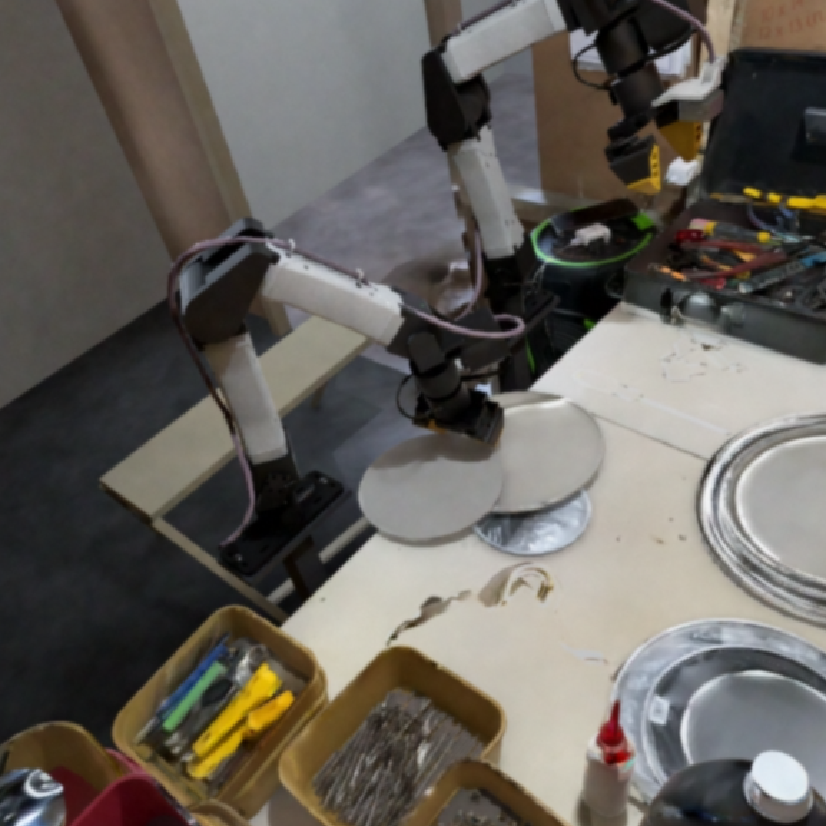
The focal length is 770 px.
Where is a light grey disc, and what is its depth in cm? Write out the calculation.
Position in the image: (433, 465)
Endpoints: (359, 487), (502, 487)
Span in the image = 502 − 359 = 143 px
Physical span ≈ 21.0 cm
Depth = focal length × physical span ÷ span in the image = 770 × 21.0 ÷ 143 = 113.1 cm
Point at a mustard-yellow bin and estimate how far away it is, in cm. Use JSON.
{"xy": [471, 710], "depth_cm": 83.4}
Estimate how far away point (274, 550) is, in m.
1.10
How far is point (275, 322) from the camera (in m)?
3.00
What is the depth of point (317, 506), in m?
1.14
